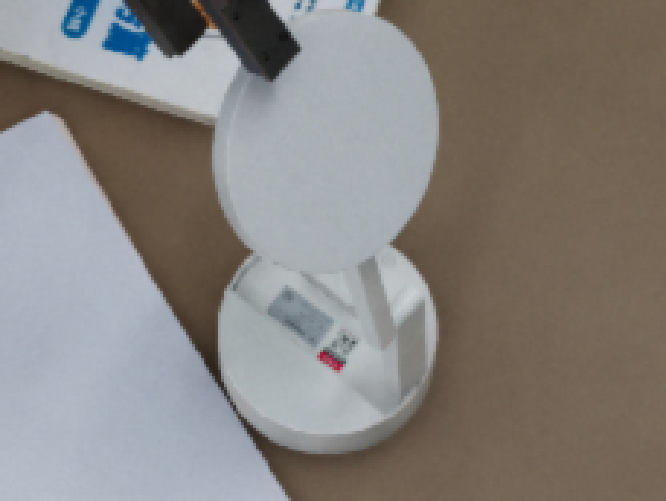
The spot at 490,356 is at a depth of 4.3ft.
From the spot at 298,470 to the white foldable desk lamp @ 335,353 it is 0.2ft.
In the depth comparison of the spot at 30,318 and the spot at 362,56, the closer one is the spot at 362,56.
